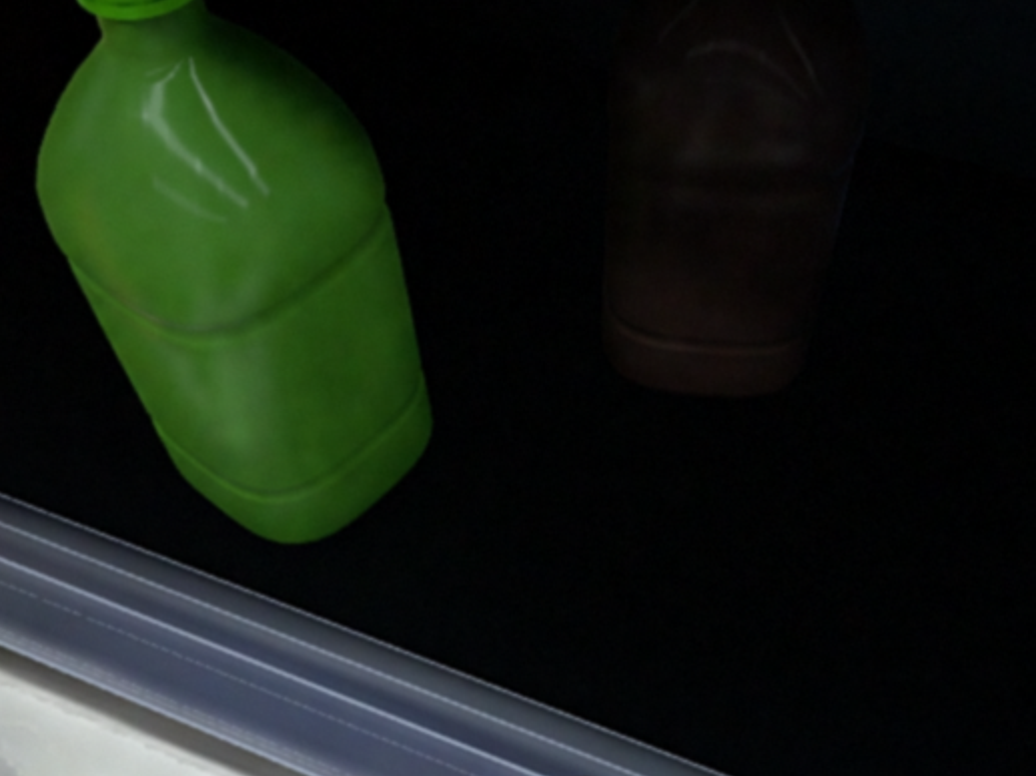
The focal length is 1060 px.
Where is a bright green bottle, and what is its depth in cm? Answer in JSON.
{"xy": [193, 127], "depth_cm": 27.8}
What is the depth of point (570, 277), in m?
0.492
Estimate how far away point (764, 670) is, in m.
0.385
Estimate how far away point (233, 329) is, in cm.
30.9
